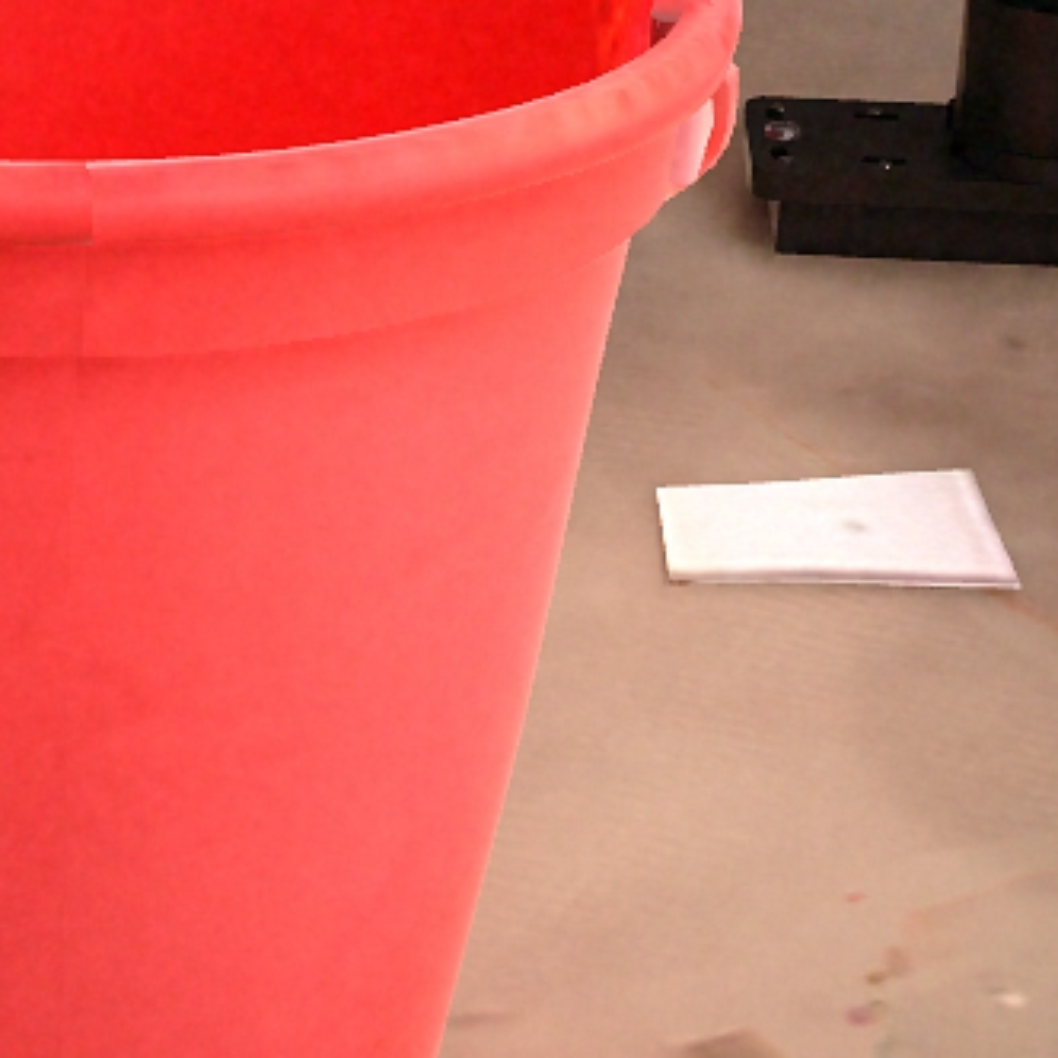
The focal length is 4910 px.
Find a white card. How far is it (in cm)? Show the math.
Location: (724, 524)
Opposite edges: (663, 525), (997, 529)
Size in the image = √((997 − 663)² + (529 − 525)²) = 334 px
Actual size ≈ 9.9 cm
Distance from the camera = focal length × actual size ÷ size in the image = 4910 × 9.9 ÷ 334 = 145.5 cm
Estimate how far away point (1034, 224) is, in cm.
162.9
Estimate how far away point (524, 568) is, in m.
1.046
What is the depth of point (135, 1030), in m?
1.039
